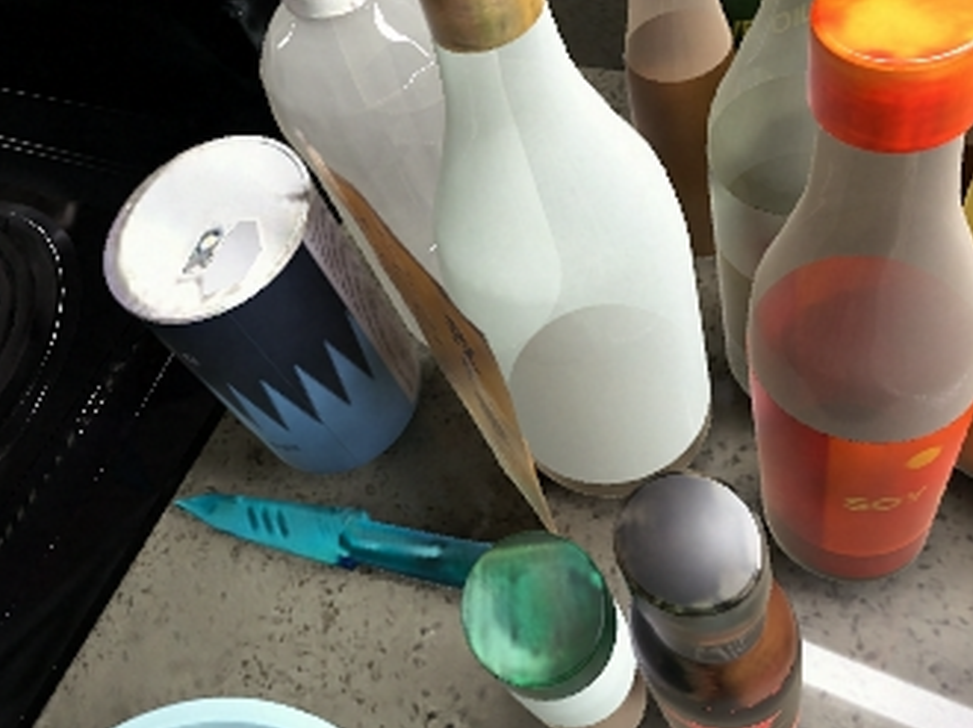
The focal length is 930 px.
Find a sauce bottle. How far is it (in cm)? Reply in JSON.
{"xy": [877, 408], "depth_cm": 22.2}
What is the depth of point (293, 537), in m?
0.405
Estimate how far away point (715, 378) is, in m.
0.393
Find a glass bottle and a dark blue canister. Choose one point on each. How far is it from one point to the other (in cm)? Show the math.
Glass bottle: pixel (529, 237), depth ≈ 26.0 cm
Dark blue canister: pixel (269, 281), depth ≈ 32.6 cm
Gap across the image ≈ 8.2 cm
Depth gap = 32.6 - 26.0 = 6.6 cm
Total distance = sqrt(gap across the image^2 + depth gap^2) = sqrt(8.2^2 + 6.6^2) = 10.5 cm
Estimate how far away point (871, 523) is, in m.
0.278
